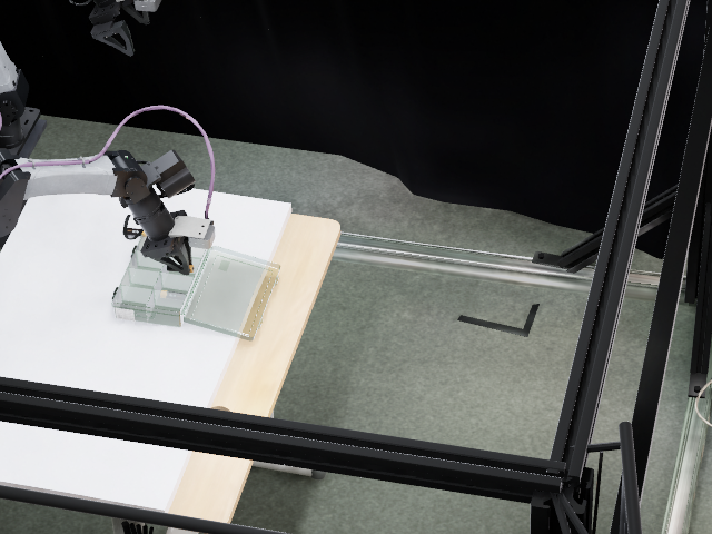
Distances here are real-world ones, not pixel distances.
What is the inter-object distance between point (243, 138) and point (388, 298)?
25.85 inches

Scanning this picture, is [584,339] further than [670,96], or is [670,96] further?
[670,96]

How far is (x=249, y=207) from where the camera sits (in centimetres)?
466.0

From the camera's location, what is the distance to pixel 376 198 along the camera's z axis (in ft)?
18.777

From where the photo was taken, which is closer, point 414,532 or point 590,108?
point 414,532

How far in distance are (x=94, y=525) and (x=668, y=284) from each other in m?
1.394

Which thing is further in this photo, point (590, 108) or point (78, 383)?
point (590, 108)

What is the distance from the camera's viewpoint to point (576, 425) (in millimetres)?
2931

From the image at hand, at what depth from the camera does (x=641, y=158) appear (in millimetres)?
3274

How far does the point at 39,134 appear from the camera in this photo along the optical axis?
4.822m

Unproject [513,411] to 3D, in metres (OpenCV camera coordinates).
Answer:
(0.336, 0.308, 5.200)

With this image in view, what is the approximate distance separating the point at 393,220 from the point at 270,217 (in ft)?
3.464

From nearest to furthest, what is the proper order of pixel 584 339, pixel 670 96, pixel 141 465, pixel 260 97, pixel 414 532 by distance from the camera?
pixel 584 339
pixel 141 465
pixel 414 532
pixel 670 96
pixel 260 97

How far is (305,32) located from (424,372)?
0.833 meters

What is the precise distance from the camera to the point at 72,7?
5.628 m

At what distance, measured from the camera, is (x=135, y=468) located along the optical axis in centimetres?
417.3

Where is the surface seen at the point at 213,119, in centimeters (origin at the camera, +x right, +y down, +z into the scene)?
(-34.3, -35.4, 585.2)

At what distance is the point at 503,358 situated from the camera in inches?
209.35

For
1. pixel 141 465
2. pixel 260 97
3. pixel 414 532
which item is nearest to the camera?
pixel 141 465

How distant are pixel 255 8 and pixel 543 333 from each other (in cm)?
98.3

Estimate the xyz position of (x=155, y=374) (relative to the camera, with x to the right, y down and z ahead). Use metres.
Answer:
(-0.357, 0.191, 4.339)

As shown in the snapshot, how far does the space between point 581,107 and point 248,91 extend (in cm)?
82.9

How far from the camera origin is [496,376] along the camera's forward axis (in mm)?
5278
